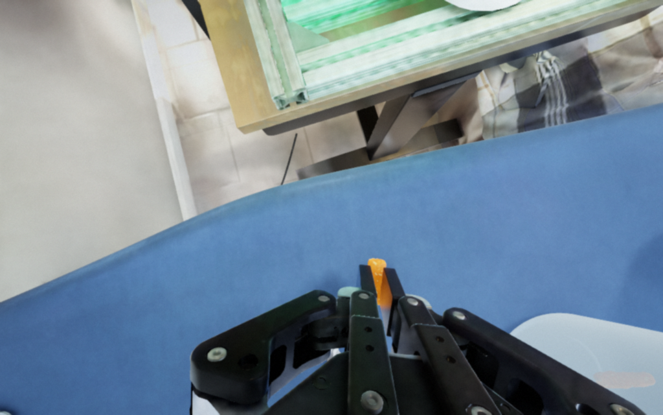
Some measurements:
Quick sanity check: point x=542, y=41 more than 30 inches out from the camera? nope
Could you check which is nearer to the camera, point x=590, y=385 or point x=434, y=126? Going with point x=590, y=385.
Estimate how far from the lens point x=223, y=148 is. Somewhere near 44.6 inches.
